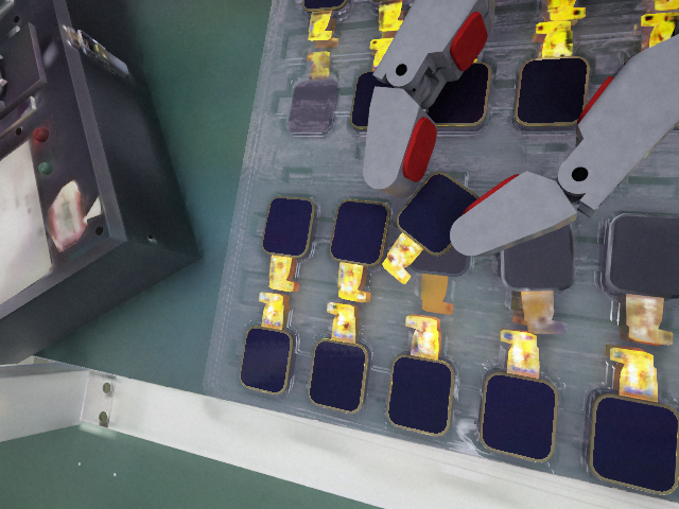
- sensor-to-watch screen at [422, 382] distance: 9.3 inches
- Euclidean distance the dark grey rounded square at [644, 281] to the watch screen at [422, 382]: 4.7 inches
- spatial distance the white rail at [389, 485] to point [452, 376]: 2.9 inches
- the white rail at [389, 485]-the dark grey rounded square at [644, 281] closer to camera: the dark grey rounded square
